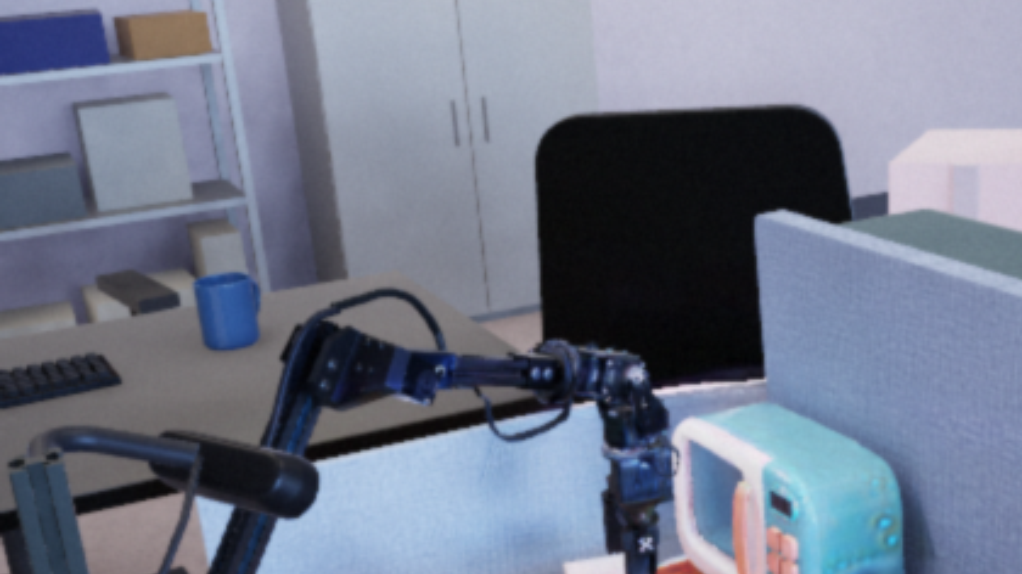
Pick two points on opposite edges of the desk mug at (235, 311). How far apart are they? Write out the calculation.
True size ≈ 8.1 cm
Opposite edges: (197, 311), (257, 311)
Apparent size = 257 − 197 = 60 px
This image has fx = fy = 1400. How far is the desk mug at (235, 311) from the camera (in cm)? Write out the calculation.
Distance = focal length × true size / apparent size = 1400 × 8.1 / 60 = 189.0 cm
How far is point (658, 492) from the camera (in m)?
1.151
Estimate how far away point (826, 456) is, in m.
1.145
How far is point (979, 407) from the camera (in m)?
1.038
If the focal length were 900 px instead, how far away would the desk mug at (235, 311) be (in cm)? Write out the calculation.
Distance = focal length × true size / apparent size = 900 × 8.1 / 60 = 121.5 cm
